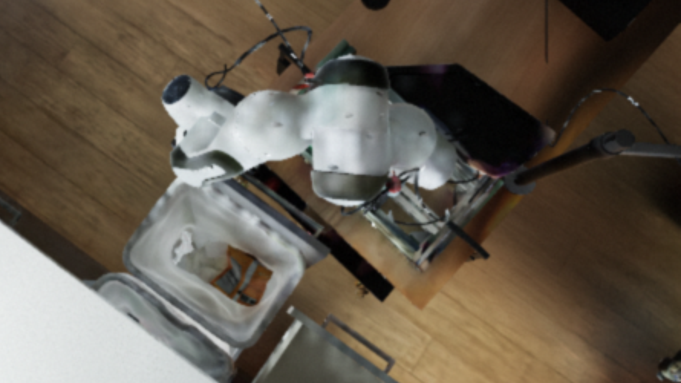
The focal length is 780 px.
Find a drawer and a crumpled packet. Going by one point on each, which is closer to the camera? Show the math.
Drawer: at (303, 369), depth: about 171.4 cm
Crumpled packet: at (251, 279), depth: about 206.5 cm
Depths: 171.4 < 206.5
Closer to the camera: drawer
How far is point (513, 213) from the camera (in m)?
2.57
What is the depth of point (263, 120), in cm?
112.9
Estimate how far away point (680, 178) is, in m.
2.62
